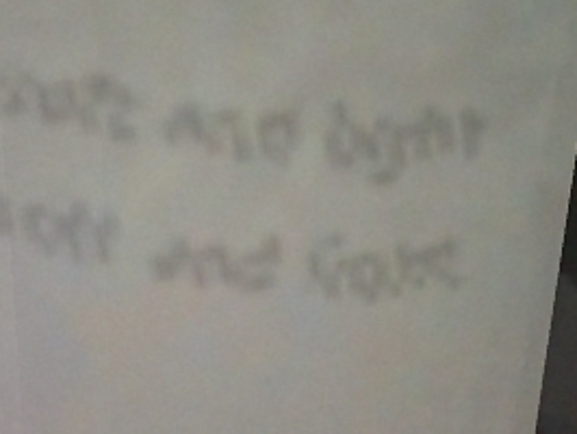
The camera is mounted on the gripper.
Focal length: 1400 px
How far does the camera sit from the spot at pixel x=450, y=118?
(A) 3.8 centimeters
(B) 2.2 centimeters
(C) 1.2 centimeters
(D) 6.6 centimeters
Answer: (D) 6.6 centimeters
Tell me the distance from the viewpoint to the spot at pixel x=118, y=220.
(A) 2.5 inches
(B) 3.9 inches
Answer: (A) 2.5 inches
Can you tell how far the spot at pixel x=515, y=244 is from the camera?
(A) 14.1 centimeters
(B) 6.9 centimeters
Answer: (B) 6.9 centimeters
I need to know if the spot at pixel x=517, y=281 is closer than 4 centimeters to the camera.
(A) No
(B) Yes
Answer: (A) No
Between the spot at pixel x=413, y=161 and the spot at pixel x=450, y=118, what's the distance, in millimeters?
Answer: 3 millimeters
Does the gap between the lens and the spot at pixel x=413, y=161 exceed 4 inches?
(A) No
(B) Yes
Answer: (A) No
